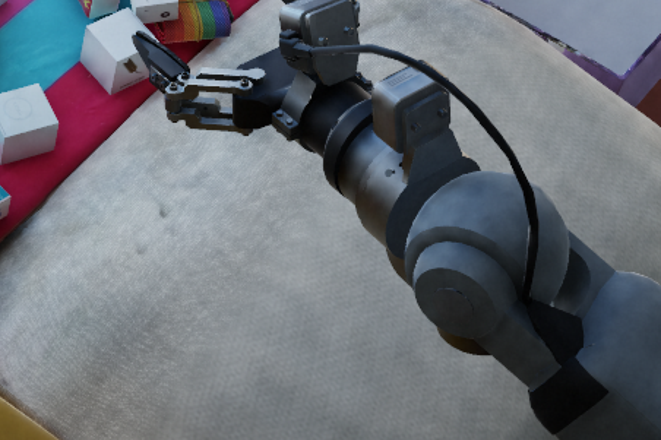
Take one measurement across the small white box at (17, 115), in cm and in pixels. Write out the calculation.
Actual span ~ 5.2 cm
Endpoints: (10, 90), (29, 157)
Span in pixels = sqrt((29 - 10)**2 + (157 - 90)**2) = 70 px
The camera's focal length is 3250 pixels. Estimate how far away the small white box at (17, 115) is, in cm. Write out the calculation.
Depth = focal length * actual span / span in pixels = 3250 * 5.2 / 70 = 241.4 cm
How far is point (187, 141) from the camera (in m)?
2.397
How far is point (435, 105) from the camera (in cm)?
191.9
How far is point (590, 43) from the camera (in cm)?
273.4
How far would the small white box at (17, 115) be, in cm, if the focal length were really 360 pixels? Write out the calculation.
Depth = focal length * actual span / span in pixels = 360 * 5.2 / 70 = 26.7 cm
